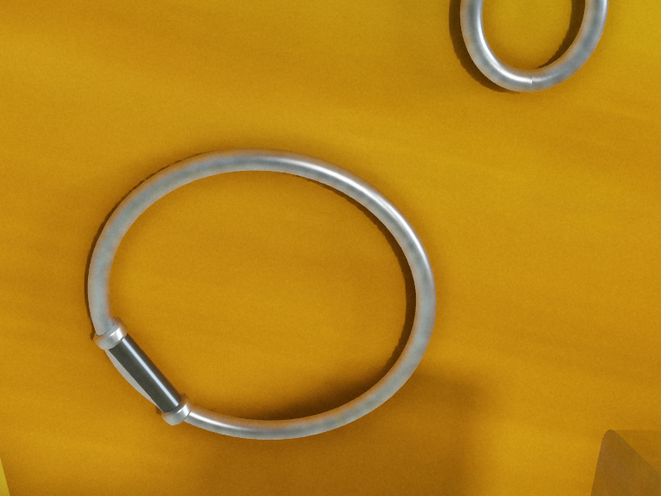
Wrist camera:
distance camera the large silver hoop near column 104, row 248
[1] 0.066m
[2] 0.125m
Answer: [2]
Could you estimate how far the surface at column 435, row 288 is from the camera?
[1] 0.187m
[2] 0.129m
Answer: [2]
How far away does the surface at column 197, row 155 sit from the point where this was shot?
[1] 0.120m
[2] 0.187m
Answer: [1]
